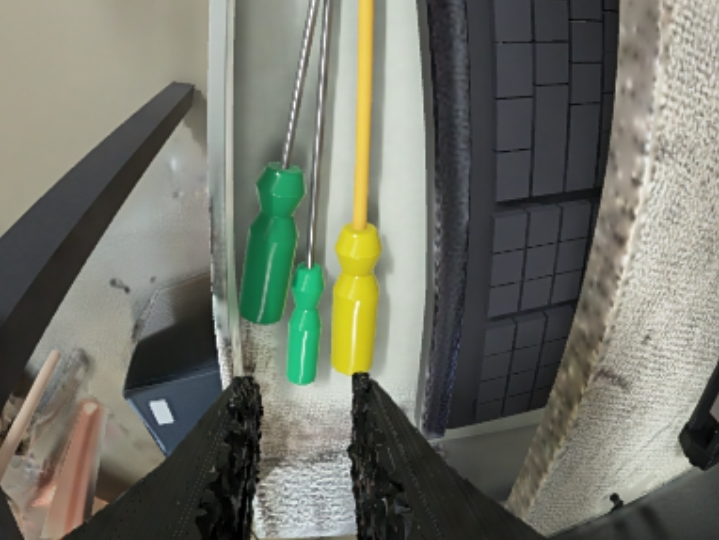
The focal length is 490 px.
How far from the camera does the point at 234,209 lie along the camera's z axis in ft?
0.728

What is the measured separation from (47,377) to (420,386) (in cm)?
102.8

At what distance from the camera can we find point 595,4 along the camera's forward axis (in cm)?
17.8

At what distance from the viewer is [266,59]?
0.190 m

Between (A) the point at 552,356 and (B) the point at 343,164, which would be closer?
(B) the point at 343,164

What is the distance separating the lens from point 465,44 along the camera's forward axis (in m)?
0.183

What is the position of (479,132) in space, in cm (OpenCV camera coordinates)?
(5.3, -5.9, 20.5)

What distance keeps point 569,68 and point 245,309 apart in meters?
0.186

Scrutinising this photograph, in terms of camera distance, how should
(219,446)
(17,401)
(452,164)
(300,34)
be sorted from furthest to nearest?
(17,401) > (452,164) > (300,34) > (219,446)

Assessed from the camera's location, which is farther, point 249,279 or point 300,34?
point 249,279

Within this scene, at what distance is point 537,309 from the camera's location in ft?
0.861

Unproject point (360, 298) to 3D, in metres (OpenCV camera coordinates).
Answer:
(0.000, 0.013, 0.233)

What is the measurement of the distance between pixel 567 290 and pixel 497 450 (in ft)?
0.442

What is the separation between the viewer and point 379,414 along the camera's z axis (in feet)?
0.256

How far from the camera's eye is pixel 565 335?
269mm

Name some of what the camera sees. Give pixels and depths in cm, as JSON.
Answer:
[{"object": "green screwdriver", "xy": [307, 292], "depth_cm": 23.3}, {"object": "yellow screwdriver", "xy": [364, 307], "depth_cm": 23.5}]

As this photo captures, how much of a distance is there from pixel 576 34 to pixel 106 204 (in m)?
0.355

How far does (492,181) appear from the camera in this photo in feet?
0.711
